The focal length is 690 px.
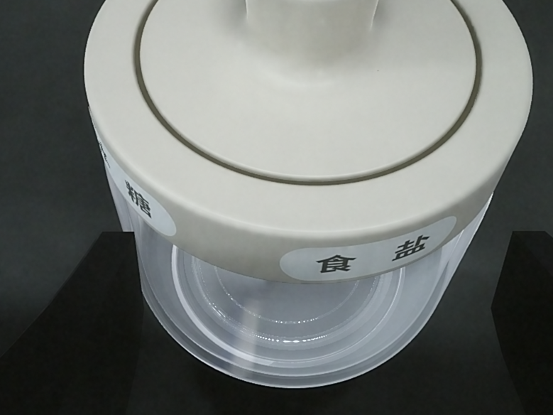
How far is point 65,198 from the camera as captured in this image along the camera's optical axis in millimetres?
199

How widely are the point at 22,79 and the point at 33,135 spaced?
0.03 metres

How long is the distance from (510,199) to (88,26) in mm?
152

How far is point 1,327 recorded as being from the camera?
0.18 meters

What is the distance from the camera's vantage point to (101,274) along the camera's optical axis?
112mm

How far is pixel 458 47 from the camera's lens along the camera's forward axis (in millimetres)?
121

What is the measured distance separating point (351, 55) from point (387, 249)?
1.28 inches

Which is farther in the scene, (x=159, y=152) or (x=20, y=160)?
(x=20, y=160)

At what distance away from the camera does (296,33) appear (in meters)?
0.11

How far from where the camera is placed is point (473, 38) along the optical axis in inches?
4.90

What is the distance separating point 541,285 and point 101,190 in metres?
0.13

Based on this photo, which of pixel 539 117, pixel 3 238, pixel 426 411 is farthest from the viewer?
pixel 539 117

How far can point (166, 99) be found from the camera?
0.371ft

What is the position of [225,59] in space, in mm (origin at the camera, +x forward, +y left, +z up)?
(117, 9, 25)

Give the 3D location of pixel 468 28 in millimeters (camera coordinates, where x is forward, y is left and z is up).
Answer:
(125, -35, 32)

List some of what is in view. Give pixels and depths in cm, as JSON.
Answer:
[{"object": "jar", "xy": [238, 249], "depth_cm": 10.7}]

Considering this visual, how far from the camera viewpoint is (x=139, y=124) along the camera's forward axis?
11.0 centimetres

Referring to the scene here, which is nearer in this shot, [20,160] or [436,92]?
[436,92]
